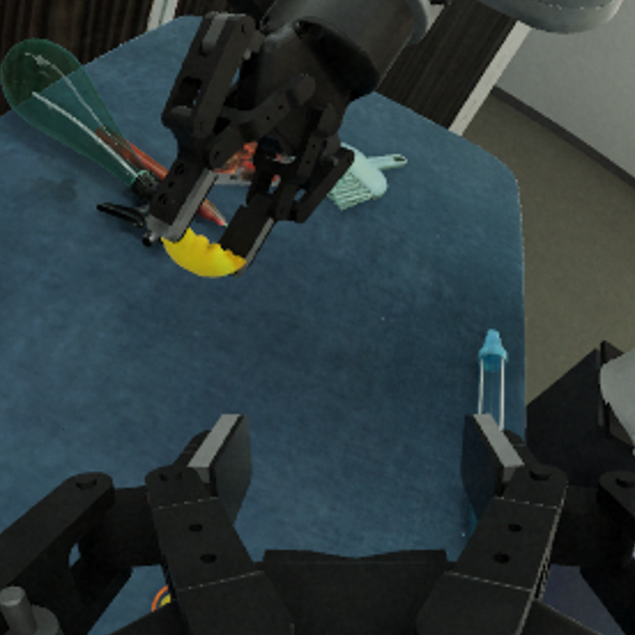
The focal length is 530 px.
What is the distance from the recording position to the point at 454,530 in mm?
416

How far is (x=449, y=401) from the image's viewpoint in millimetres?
506

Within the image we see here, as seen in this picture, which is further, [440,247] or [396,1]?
[440,247]

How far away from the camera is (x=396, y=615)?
0.066 m

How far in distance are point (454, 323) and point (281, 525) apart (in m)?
0.316

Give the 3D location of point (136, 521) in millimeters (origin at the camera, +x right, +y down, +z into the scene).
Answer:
(-39, 42, 101)

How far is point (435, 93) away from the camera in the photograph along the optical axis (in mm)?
1517

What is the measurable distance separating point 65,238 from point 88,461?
0.732ft

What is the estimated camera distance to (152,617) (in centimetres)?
6.5

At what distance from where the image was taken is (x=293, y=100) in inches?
9.59

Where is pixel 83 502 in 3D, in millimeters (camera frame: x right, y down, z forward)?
(-48, 37, 95)

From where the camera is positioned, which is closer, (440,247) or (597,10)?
(597,10)

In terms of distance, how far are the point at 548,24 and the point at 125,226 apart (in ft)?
1.347

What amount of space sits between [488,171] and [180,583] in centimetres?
92.2

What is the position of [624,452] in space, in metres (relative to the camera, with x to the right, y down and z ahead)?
(0.397, 0.173, 0.587)

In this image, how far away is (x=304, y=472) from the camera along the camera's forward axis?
40.5cm

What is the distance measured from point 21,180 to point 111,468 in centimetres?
32.6

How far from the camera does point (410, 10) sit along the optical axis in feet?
0.812

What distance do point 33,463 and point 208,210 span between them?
0.999 feet

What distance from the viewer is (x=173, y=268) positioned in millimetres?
486
